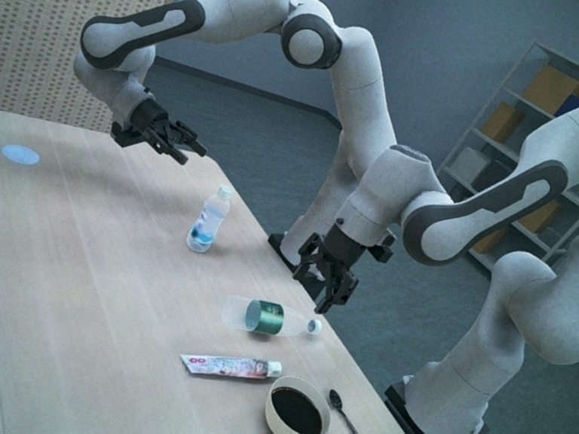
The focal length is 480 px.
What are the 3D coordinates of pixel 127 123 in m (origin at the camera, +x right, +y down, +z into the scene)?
(-0.357, -0.207, 1.070)

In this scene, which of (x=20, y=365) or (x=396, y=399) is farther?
(x=396, y=399)

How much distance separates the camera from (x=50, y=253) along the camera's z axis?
0.889 m

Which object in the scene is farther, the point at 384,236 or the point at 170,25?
the point at 170,25

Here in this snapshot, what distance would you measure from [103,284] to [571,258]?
32.68 inches

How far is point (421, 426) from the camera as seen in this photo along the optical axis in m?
0.969

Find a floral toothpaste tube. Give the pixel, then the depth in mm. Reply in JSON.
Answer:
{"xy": [217, 366], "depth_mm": 843}

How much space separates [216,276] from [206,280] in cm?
3.6

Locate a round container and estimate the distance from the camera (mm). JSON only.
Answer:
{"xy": [299, 407], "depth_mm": 837}

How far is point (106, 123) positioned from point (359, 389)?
146.0 cm

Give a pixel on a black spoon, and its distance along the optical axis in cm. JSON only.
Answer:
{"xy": [336, 400], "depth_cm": 94.2}

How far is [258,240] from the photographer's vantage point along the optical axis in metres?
1.304

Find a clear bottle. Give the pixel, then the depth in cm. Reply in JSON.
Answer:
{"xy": [261, 319], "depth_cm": 95.6}

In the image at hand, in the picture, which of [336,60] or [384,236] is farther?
[336,60]

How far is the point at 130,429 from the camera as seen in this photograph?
688mm

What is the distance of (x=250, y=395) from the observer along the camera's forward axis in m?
0.849

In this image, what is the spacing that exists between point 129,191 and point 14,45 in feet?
2.537

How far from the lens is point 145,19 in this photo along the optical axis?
93.2cm

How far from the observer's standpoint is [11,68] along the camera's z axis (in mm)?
1587

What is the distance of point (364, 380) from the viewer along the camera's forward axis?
1.044 meters

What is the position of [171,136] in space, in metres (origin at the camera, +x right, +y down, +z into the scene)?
(-0.254, -0.174, 1.043)
